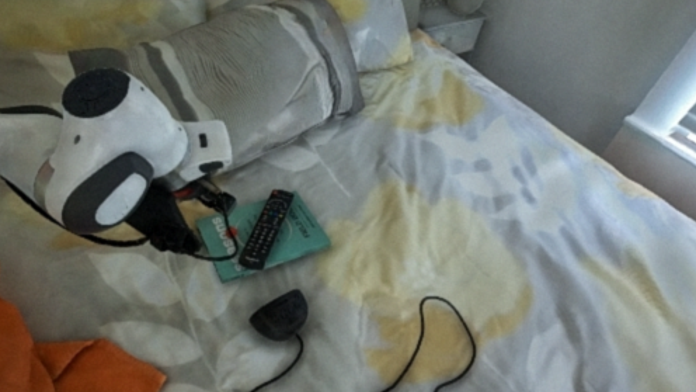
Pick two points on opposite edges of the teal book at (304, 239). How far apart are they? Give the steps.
Actual size ≈ 9.8 cm
Opposite edges: (280, 230), (325, 247)
Size in the image = √((325 − 280)² + (247 − 230)²) = 48 px
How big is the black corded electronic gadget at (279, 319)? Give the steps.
Actual size ≈ 9.5 cm
Opposite edges: (259, 332), (307, 304)
Size in the image = √((307 − 259)² + (332 − 304)²) = 56 px
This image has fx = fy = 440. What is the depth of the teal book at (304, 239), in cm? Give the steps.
Depth = focal length × actual size / size in the image = 440 × 9.8 / 48 = 89.8 cm
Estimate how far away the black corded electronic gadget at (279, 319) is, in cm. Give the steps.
Depth = focal length × actual size / size in the image = 440 × 9.5 / 56 = 74.6 cm
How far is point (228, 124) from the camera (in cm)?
95.3
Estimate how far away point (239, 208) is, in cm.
93.0
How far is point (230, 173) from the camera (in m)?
1.019
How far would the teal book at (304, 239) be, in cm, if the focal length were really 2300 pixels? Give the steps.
Depth = focal length × actual size / size in the image = 2300 × 9.8 / 48 = 469.6 cm
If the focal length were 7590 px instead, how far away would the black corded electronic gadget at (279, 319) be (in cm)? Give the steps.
Depth = focal length × actual size / size in the image = 7590 × 9.5 / 56 = 1287.6 cm
